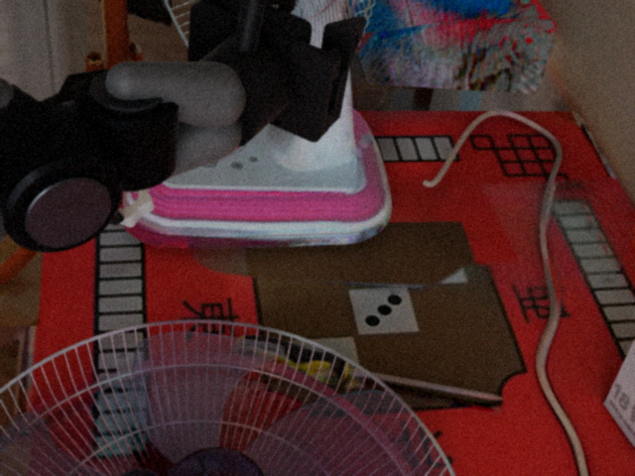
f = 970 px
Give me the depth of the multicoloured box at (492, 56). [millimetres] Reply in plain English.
Roughly 1346 mm from the viewpoint.
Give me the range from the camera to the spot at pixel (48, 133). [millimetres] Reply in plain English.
Its depth is about 499 mm.
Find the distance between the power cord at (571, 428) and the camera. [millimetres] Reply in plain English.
It's 909 mm away.
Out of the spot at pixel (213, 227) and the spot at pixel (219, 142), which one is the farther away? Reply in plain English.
The spot at pixel (213, 227) is more distant.
